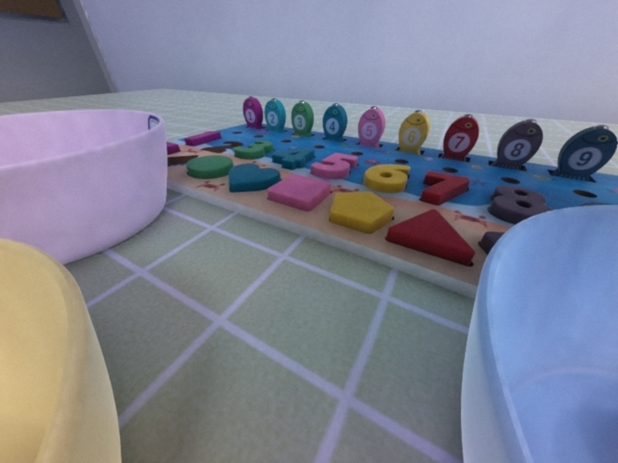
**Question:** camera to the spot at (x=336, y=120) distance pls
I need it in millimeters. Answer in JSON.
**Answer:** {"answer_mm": 234}

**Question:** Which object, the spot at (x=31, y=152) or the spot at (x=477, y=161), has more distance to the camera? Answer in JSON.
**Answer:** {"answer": "spot at (x=477, y=161)"}

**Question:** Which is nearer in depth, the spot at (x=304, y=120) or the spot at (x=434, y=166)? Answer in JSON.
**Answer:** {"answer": "spot at (x=434, y=166)"}

